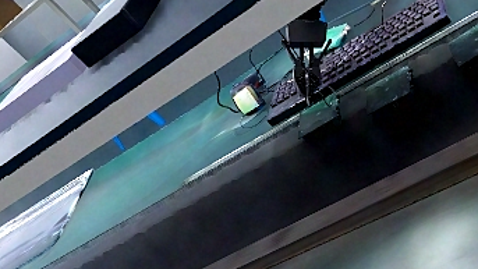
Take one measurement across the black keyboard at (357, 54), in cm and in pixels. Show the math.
True size ≈ 44.0 cm
Opposite edges: (270, 106), (445, 4)
Size in pixels = sqrt((445 - 270)^2 + (106 - 4)^2) = 203 px
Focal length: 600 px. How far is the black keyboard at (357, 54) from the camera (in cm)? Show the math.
Distance from the camera = focal length * true size / size in pixels = 600 * 44.0 / 203 = 130.0 cm
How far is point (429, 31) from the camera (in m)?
1.18
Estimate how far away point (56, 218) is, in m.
1.78
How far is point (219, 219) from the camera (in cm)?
119.0
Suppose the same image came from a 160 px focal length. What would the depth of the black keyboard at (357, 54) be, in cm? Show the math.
Distance from the camera = focal length * true size / size in pixels = 160 * 44.0 / 203 = 34.7 cm
